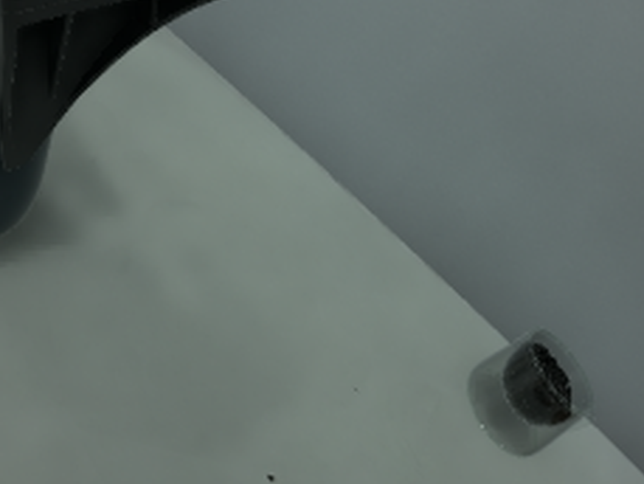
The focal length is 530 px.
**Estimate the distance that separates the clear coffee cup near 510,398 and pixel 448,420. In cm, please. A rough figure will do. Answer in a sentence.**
The 3D distance between the clear coffee cup near 510,398 and pixel 448,420 comes to 5 centimeters.

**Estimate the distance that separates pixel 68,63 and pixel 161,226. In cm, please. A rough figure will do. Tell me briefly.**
The 3D distance between pixel 68,63 and pixel 161,226 comes to 18 centimeters.

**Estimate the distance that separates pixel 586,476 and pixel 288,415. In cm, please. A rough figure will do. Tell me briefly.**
The 3D distance between pixel 586,476 and pixel 288,415 comes to 35 centimeters.

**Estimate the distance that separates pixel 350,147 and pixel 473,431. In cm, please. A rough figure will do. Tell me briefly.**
The 3D distance between pixel 350,147 and pixel 473,431 comes to 32 centimeters.

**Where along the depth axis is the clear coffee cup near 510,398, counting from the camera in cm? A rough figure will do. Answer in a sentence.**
Seen from the camera, the clear coffee cup near 510,398 lies at a depth of 40 centimeters.

